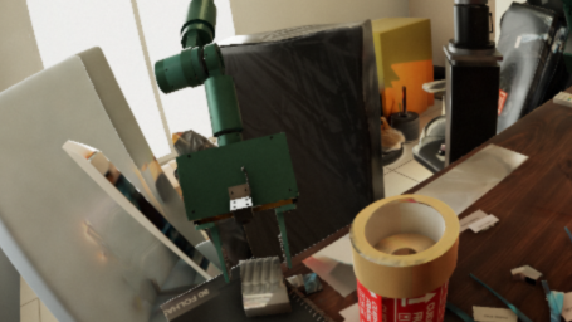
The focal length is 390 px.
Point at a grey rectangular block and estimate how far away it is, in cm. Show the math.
Pixel: (264, 291)
Endpoints: (242, 289), (285, 283)
Span in pixels = √((285 - 242)² + (289 - 283)²) = 43 px
Physical span ≈ 5.7 cm
Distance = focal length · physical span / span in pixels = 390 · 5.7 / 43 = 51.7 cm
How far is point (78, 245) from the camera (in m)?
0.76
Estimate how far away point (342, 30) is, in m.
0.61
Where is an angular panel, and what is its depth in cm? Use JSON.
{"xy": [174, 239], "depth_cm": 50.9}
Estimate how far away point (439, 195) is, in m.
0.67
